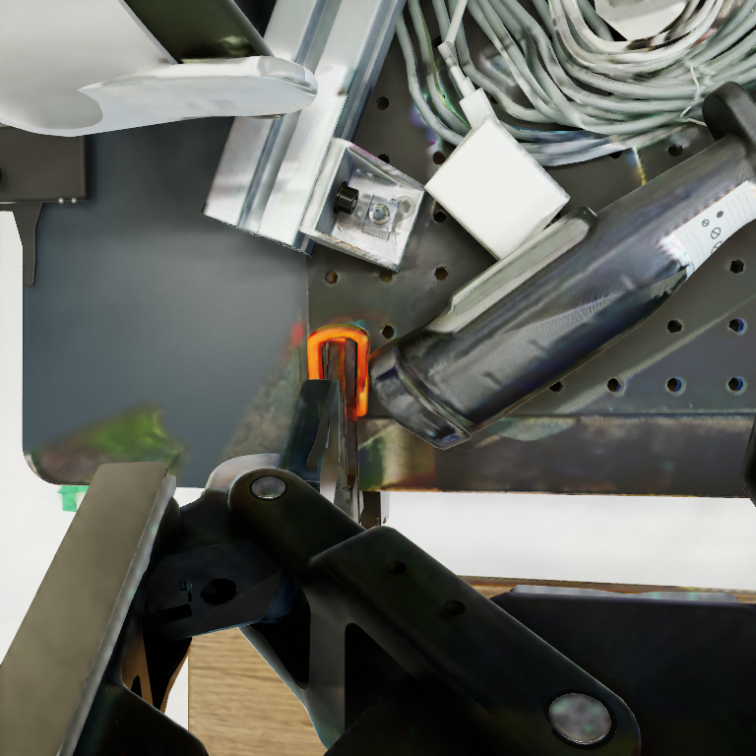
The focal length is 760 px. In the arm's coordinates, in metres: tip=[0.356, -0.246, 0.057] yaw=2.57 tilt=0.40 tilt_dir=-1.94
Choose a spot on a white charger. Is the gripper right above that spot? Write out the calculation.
White charger: at (516, 184)
Where the gripper would land: (498, 373)
Offset right in the picture: about 0.003 m
Offset up in the picture: about 0.076 m
Picture right, in the arm's axes = (cos(yaw), sin(yaw)) = (cos(2.57), sin(2.57)) = (-0.841, 0.541)
Picture up, in the arm's axes = (-sin(yaw), cos(yaw)) = (-0.541, -0.841)
Move = offset right * picture right + offset up * picture up = 0.003 * (-0.841, 0.541) + 0.076 * (-0.541, -0.841) = (-0.044, -0.062) m
New position = tip + move = (0.356, -0.246) + (-0.044, -0.062) = (0.312, -0.308) m
Length of the move = sqrt((-0.044)^2 + (-0.062)^2) = 0.076 m
Lined up (within 0.02 m)? 0.076 >= 0.02, so no
